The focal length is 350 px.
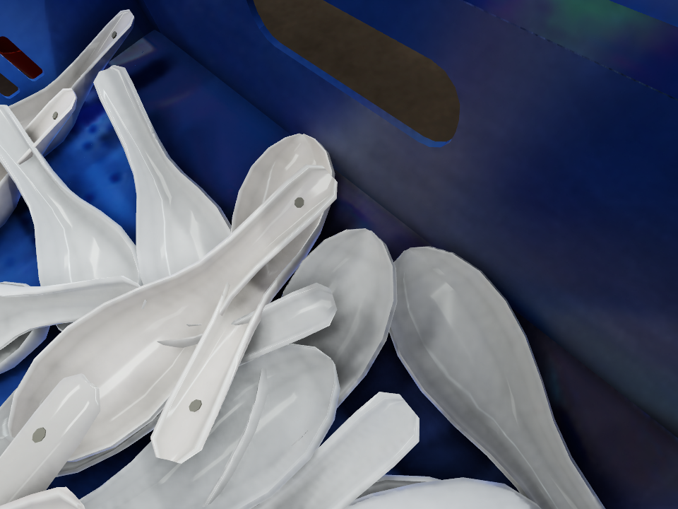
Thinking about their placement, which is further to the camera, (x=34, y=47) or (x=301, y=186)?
(x=34, y=47)

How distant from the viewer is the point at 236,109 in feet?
0.612

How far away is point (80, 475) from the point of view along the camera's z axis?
132 millimetres

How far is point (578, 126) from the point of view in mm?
65

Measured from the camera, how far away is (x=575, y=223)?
80 mm

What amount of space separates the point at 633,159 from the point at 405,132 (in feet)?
0.193

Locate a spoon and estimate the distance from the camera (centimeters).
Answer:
(75,255), 16.5 centimeters

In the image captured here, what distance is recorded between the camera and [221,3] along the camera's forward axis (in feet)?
0.452

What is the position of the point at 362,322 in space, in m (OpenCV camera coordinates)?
(0.009, 0.025, 0.127)

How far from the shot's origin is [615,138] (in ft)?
0.201

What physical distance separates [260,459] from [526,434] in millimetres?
83

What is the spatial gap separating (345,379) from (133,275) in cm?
10.4

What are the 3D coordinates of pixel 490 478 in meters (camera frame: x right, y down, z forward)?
(0.049, 0.071, 0.110)

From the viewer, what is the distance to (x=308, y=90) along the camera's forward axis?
5.19 inches

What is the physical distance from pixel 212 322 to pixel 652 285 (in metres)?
0.121

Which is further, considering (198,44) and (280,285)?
(198,44)

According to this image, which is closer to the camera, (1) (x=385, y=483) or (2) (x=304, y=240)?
(1) (x=385, y=483)

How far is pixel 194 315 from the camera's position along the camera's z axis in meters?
0.132
